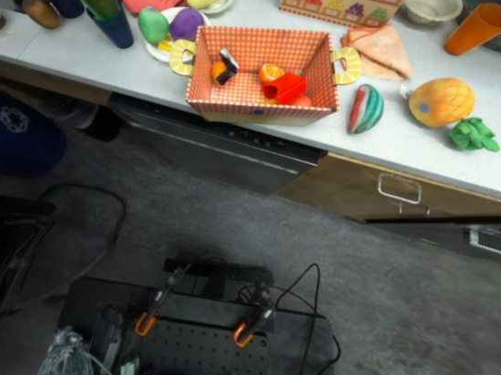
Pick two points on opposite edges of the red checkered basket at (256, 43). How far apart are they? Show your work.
Physical size ~ 31.9 cm
Edges: (174, 72), (355, 81)
Size in the image = sqrt((355 - 174)**2 + (81 - 72)**2) = 181 px
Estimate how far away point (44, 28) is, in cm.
49.7
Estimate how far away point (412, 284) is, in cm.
109.3
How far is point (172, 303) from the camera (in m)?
0.41
